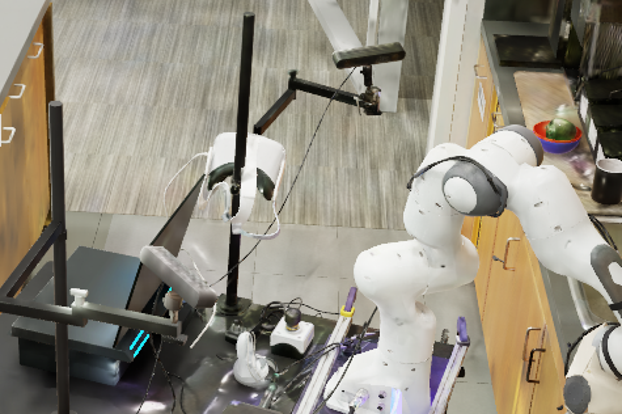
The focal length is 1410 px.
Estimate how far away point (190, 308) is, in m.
3.226
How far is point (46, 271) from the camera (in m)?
3.401
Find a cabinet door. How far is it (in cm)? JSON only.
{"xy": [523, 308], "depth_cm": 384.5}
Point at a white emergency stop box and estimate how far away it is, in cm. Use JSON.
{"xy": [296, 339], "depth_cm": 309.0}
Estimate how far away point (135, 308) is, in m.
2.958
